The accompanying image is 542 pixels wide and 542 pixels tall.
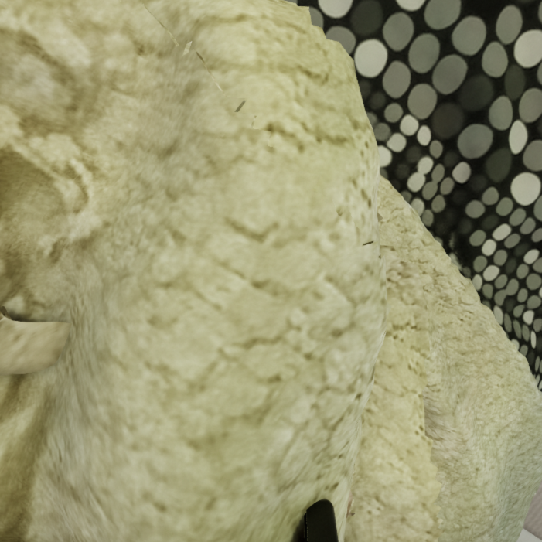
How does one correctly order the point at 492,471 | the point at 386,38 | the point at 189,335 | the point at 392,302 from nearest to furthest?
1. the point at 189,335
2. the point at 392,302
3. the point at 386,38
4. the point at 492,471

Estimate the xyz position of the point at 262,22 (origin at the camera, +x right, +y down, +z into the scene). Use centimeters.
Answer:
(-0.2, -5.0, 6.8)

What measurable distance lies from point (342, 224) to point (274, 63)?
3.4 cm

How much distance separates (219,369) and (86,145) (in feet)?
0.210

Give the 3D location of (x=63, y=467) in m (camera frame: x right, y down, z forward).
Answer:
(-0.042, 0.039, 0.082)

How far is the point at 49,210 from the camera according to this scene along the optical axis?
3.79 inches

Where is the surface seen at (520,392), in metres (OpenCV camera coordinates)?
(0.189, 0.090, 0.274)

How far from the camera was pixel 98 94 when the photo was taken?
3.17 inches

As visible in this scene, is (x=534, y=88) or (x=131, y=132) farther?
(x=534, y=88)

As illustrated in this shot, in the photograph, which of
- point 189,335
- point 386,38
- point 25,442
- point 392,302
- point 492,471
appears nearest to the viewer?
point 189,335

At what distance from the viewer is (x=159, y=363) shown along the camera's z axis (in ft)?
0.223

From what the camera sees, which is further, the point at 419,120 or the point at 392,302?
the point at 419,120

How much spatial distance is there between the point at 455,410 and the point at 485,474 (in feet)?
0.255

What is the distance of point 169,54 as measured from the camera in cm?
7.2

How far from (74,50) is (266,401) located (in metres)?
0.078

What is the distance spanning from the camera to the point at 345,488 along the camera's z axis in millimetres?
99

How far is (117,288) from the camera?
7.8 centimetres

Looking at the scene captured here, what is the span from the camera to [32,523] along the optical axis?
0.088 meters

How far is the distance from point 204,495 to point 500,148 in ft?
0.866

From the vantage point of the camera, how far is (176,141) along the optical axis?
73 mm

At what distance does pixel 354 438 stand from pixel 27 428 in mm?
77

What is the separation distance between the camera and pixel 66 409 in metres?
0.088
